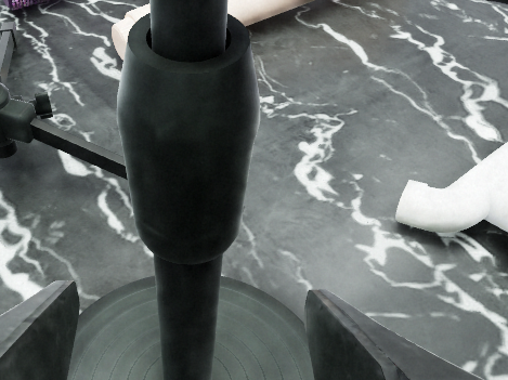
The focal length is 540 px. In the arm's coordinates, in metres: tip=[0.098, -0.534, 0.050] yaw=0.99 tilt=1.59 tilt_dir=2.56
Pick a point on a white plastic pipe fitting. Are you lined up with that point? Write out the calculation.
White plastic pipe fitting: pixel (492, 185)
Spot straight below the gripper: (191, 377)
Gap right in the image: about 0.134 m
Gap up in the image: about 0.093 m
Image right, in the arm's axes = (cos(yaw), sin(yaw)) = (cos(0.99), sin(0.99)) = (0.549, 0.836)
Image up, in the arm's axes = (-sin(yaw), cos(yaw)) = (-0.836, 0.549)
Move = gap right * image right + gap up * image up = 0.134 * (0.549, 0.836) + 0.093 * (-0.836, 0.549) = (-0.004, 0.163) m
Goal = tip + move = (0.098, -0.534) + (-0.004, 0.163) = (0.094, -0.371) m
Length of the move = sqrt((-0.004)^2 + 0.163^2) = 0.163 m
Lined up (within 0.02 m)? 0.163 >= 0.02, so no
